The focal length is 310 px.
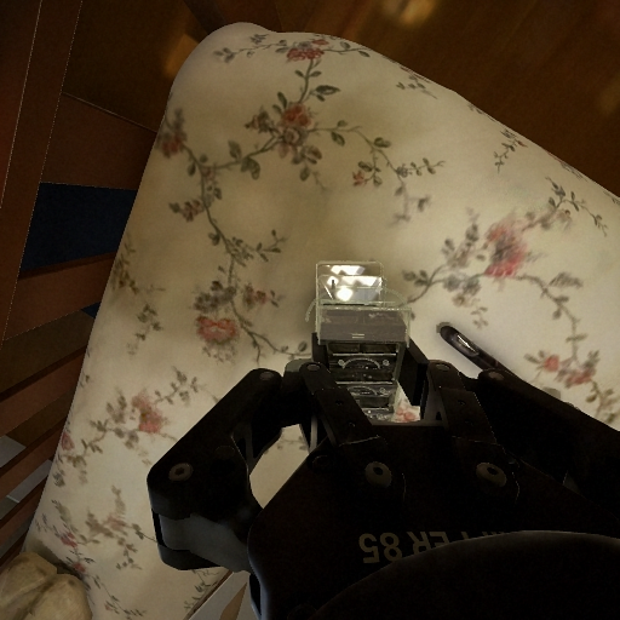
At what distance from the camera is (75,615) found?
14.72 inches

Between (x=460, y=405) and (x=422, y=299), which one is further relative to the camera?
(x=422, y=299)

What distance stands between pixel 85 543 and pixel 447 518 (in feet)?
1.553

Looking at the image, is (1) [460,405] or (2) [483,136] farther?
(2) [483,136]

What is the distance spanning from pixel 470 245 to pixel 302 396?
0.178m

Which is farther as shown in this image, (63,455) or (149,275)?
(63,455)

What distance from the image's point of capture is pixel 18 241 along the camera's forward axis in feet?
0.596

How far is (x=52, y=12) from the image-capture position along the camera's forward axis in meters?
0.138

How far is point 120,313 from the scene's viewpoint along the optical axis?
26.8 cm

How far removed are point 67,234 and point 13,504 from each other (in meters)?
1.164

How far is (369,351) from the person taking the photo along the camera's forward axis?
0.524 feet

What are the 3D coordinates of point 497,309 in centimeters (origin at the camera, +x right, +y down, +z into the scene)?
(14.3, 0.0, 23.7)

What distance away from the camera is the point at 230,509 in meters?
0.073

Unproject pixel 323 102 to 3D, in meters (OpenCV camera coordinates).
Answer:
(0.010, -0.142, 0.212)

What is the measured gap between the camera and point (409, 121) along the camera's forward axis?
0.718 ft

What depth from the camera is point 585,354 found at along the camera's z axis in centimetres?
23.6

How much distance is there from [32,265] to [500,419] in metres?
1.111
